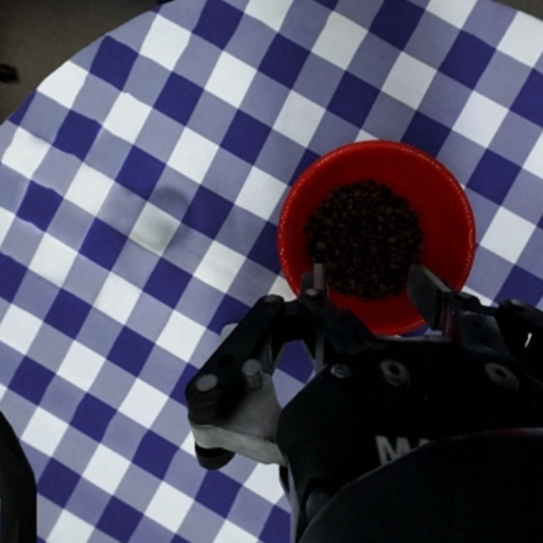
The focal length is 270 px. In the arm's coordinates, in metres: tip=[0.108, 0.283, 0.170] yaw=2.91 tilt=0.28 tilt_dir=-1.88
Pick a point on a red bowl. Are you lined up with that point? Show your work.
Red bowl: pixel (438, 184)
Spot straight below the gripper: (343, 261)
Error right in the image ≈ 0.074 m
Error up in the image ≈ 0.069 m
Image right, in the arm's axes = (cos(yaw), sin(yaw)) = (cos(2.91), sin(2.91)) = (-0.973, 0.230)
Image up, in the arm's axes = (-sin(yaw), cos(yaw)) = (-0.230, -0.973)
Move = error right × image right + error up × image up = 0.074 × (-0.973, 0.230) + 0.069 × (-0.230, -0.973) = (-0.088, -0.050) m
Target = tip + move = (0.108, 0.283) + (-0.088, -0.050) = (0.020, 0.233) m
Length of the move = √((-0.088)² + (-0.050)²) = 0.101 m
Lined up (within 0.02 m)? 0.101 ≥ 0.02, so no
